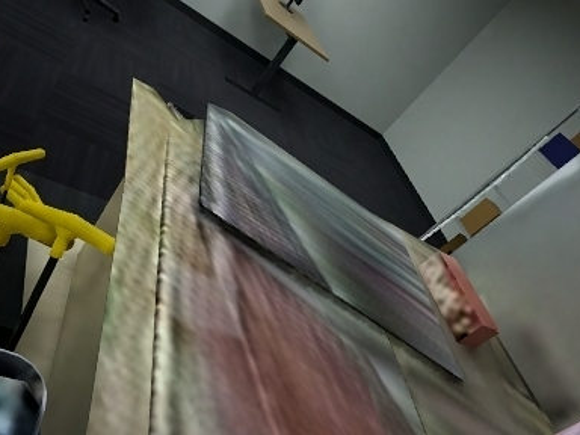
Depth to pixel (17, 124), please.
2071 millimeters
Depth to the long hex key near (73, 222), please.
462 millimeters
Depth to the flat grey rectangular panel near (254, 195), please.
527 millimeters
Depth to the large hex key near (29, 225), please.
456 millimeters
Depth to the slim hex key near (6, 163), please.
469 millimeters
